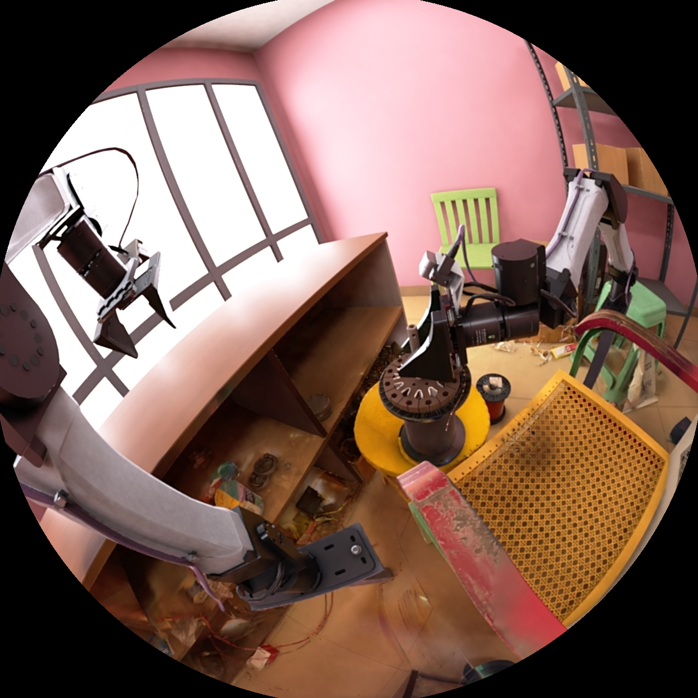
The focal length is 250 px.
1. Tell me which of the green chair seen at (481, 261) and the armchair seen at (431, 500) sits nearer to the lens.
the armchair
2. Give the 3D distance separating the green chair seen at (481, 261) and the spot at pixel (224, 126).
approx. 1758 mm
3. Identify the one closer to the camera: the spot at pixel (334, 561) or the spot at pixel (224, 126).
the spot at pixel (334, 561)
